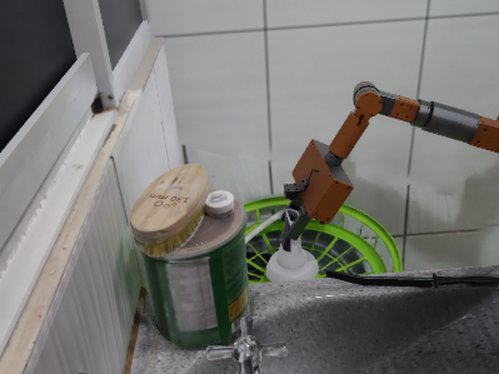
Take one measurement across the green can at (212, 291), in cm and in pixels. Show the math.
True size ≈ 12.0 cm
Opposite edges: (151, 302), (248, 286)
Size in pixels = √((248 - 151)² + (302 - 286)²) = 98 px
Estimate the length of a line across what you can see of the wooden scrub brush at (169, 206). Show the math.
True size ≈ 7.3 cm
Opposite edges: (146, 187), (195, 227)
Size in pixels = √((195 - 146)² + (227 - 187)²) = 63 px
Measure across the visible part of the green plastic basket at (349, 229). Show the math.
True size ≈ 14.6 cm
Opposite edges: (348, 205), (352, 266)
Size in pixels = √((352 - 348)² + (266 - 205)²) = 61 px
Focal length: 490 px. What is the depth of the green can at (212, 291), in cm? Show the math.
Depth = focal length · true size / size in pixels = 490 · 12.0 / 98 = 60.0 cm
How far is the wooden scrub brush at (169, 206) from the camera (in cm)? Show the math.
Depth = focal length · true size / size in pixels = 490 · 7.3 / 63 = 56.8 cm
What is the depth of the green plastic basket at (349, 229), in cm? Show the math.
Depth = focal length · true size / size in pixels = 490 · 14.6 / 61 = 117.3 cm
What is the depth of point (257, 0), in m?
0.998
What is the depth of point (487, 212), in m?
1.298
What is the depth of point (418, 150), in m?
1.194
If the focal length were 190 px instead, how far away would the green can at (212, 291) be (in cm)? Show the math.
Depth = focal length · true size / size in pixels = 190 · 12.0 / 98 = 23.3 cm
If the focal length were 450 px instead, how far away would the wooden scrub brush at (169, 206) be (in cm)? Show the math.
Depth = focal length · true size / size in pixels = 450 · 7.3 / 63 = 52.1 cm
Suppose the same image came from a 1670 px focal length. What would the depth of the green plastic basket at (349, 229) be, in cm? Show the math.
Depth = focal length · true size / size in pixels = 1670 · 14.6 / 61 = 399.7 cm
